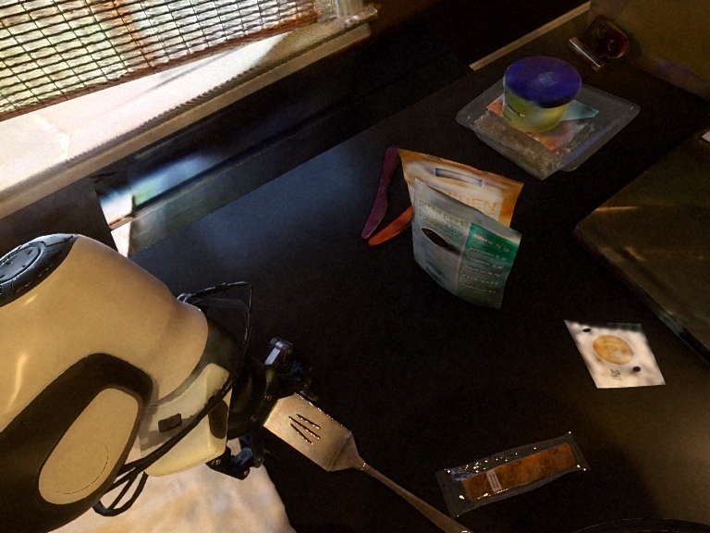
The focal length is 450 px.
Measured from the camera, the green tub at (x=540, y=81) is 24in away.
Measured point to point, the small white packet at (x=610, y=354) and the brown wrapped snack bar at (x=471, y=488) are 9in apart.
The distance of the dark red clamp at (x=595, y=38) from the spot at pixel (x=369, y=134) is about 16in.
The camera sees the dark red clamp at (x=595, y=38) at a depth of 30in.
Of the pair the small white packet at (x=610, y=354) and the clear plastic food container at (x=585, y=117), the one farther out is the clear plastic food container.
Along the camera's viewing axis, the green grey pouch at (x=460, y=263) is 21in out.
